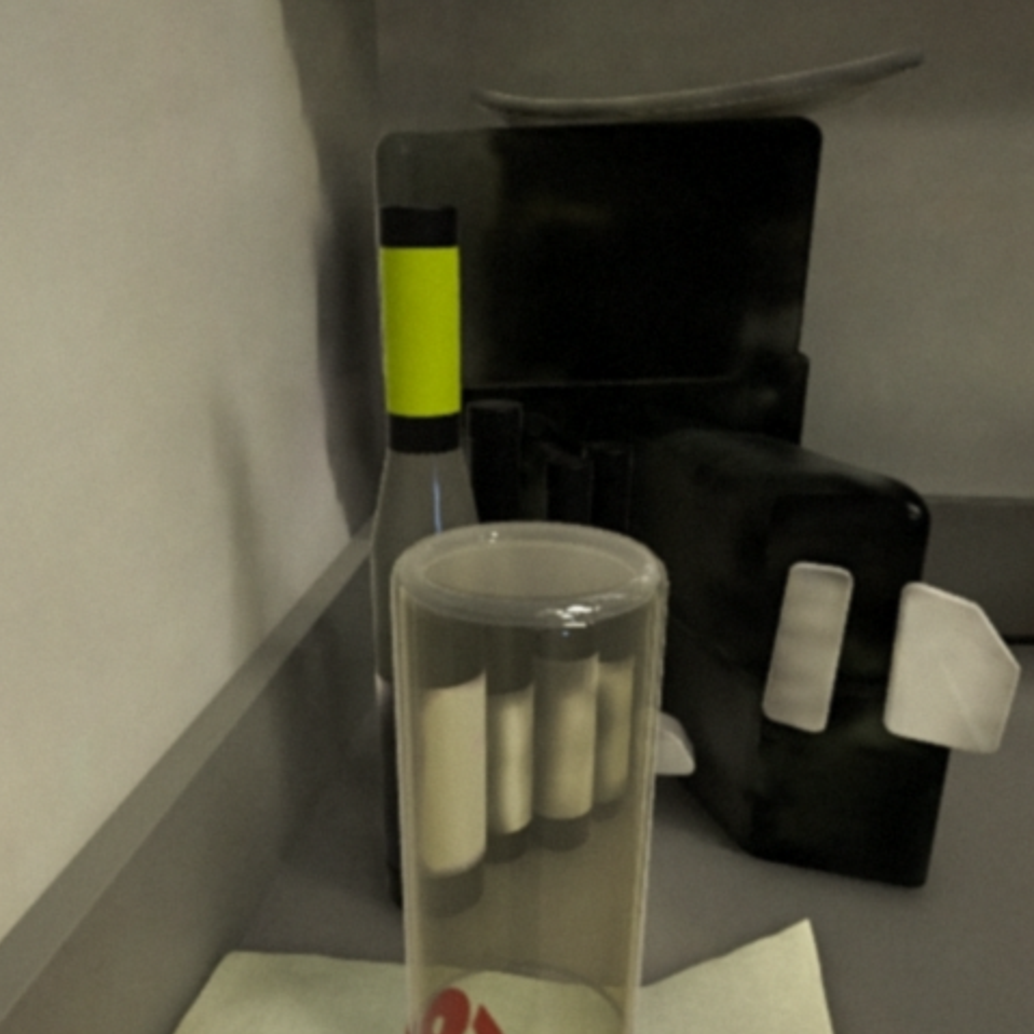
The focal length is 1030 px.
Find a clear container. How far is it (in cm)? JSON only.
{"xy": [553, 795], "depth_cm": 29.1}
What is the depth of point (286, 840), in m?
0.505
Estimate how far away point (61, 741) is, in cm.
33.4
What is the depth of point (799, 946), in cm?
43.1
